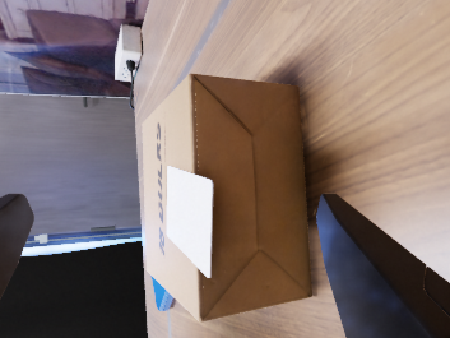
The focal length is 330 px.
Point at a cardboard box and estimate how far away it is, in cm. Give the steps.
Location: (249, 119)
Endpoints: (216, 76), (231, 314)
Apparent size = √((231 − 216)² + (314 − 76)²) = 238 px
Physical size ≈ 15.1 cm
Distance from the camera = focal length × physical size / apparent size = 330 × 15.1 / 238 = 20.9 cm
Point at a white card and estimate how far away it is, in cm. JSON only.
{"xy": [195, 214], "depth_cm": 19.3}
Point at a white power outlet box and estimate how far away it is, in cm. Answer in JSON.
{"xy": [134, 50], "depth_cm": 75.3}
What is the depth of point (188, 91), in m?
0.205
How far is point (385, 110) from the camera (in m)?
0.178
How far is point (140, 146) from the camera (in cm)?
81.2
